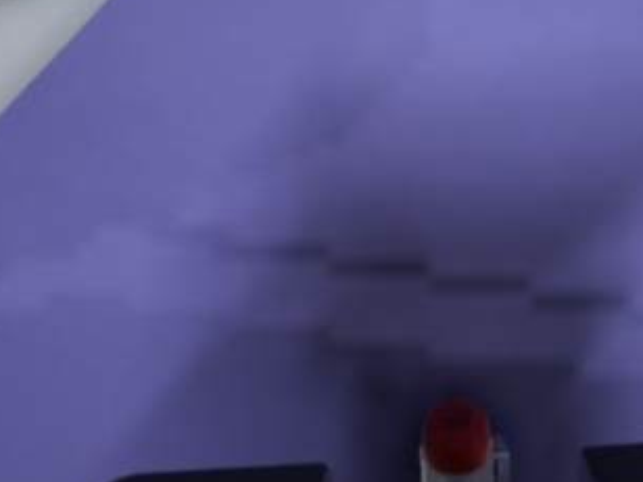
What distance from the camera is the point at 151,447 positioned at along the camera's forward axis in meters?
0.144

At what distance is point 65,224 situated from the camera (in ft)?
0.419

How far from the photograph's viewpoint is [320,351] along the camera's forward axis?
126mm

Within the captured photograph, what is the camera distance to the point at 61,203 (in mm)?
126

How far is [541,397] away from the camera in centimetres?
11.9

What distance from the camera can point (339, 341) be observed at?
0.125 meters

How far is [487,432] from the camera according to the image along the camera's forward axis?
0.113m

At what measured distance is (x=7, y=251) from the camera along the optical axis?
0.133 metres
